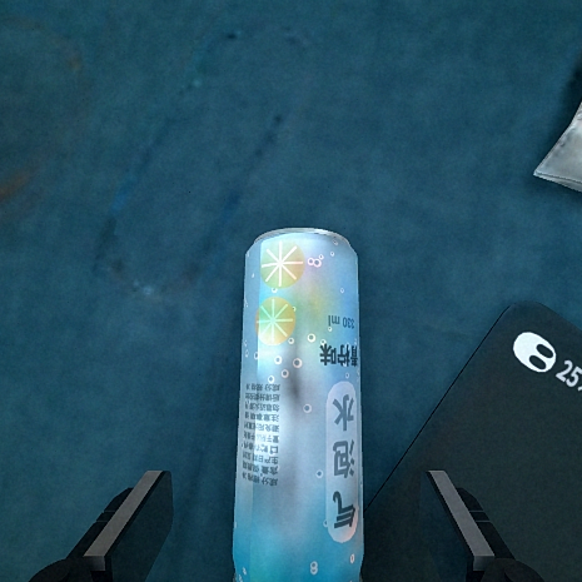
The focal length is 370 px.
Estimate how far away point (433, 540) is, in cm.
11.2
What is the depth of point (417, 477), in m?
0.19
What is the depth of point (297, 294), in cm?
15.1
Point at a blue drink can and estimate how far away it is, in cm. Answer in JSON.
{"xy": [299, 553], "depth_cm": 13.1}
